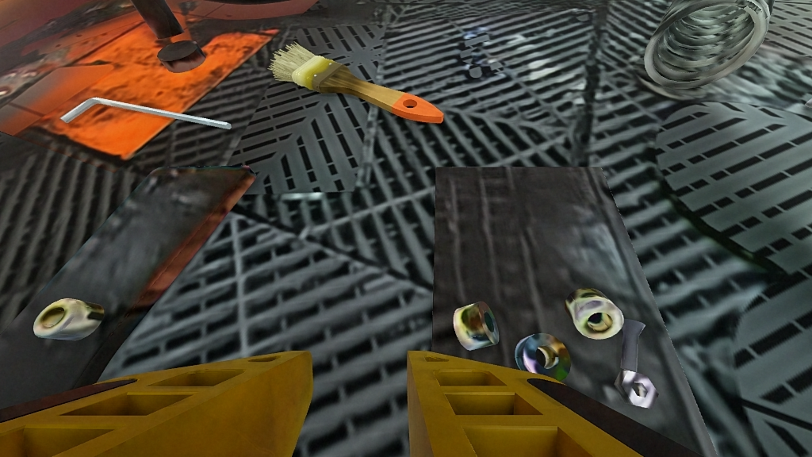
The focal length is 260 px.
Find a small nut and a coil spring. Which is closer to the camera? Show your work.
Small nut: pixel (647, 397), depth ≈ 10.3 cm
Coil spring: pixel (680, 10), depth ≈ 17.5 cm
Comparison: 10.3 < 17.5
Closer: small nut
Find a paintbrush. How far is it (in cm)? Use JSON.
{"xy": [335, 76], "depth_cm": 22.8}
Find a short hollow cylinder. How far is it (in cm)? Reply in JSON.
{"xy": [468, 323], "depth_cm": 10.8}
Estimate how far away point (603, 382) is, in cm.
11.0
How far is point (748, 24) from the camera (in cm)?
20.1
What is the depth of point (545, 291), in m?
0.130
